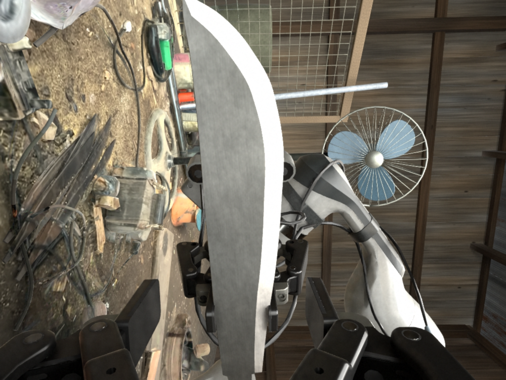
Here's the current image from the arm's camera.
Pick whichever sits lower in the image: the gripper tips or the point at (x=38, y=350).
the point at (x=38, y=350)
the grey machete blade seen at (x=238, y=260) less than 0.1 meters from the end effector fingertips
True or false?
true
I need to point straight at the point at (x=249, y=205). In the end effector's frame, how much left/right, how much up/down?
right: 0.007 meters and up: 0.029 meters
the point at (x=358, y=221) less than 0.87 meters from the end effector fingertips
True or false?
true
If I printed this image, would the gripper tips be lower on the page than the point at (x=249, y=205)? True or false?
true
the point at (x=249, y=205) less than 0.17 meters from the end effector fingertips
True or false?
true
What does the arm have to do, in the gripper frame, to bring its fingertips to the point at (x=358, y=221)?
right: 0.175 meters, down: 0.052 meters and forward: 0.315 meters
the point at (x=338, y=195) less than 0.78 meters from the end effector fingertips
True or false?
true
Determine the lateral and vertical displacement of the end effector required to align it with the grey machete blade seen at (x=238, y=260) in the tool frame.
left: 0.001 meters and down: 0.014 meters
